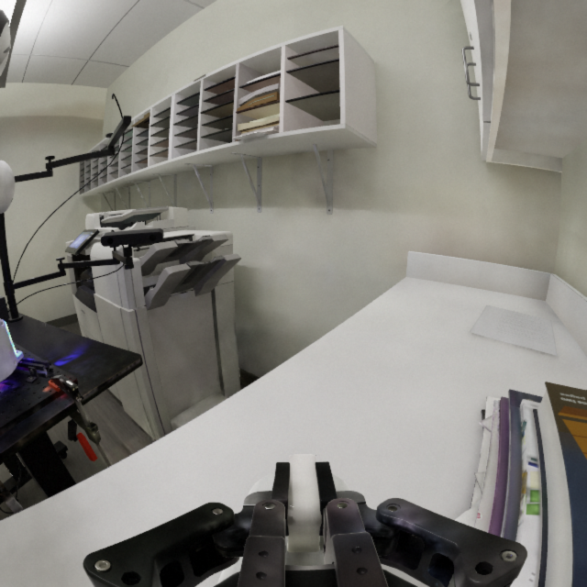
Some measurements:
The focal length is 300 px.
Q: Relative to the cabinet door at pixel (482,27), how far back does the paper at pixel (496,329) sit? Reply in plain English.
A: The paper at pixel (496,329) is 39.1 centimetres farther back.
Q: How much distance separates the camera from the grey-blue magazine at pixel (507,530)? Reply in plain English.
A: Around 12.7 centimetres.
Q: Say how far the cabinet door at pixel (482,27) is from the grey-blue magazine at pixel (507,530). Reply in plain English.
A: Just about 48.7 centimetres.
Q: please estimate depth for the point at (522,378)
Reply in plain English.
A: About 38.0 centimetres.
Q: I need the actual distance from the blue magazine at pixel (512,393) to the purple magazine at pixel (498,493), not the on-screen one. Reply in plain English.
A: I'd say 16.6 centimetres.
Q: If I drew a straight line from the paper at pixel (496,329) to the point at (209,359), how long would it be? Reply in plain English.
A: 125.2 centimetres
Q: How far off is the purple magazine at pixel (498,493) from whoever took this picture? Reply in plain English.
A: About 16.7 centimetres.
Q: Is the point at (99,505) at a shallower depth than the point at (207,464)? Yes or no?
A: yes
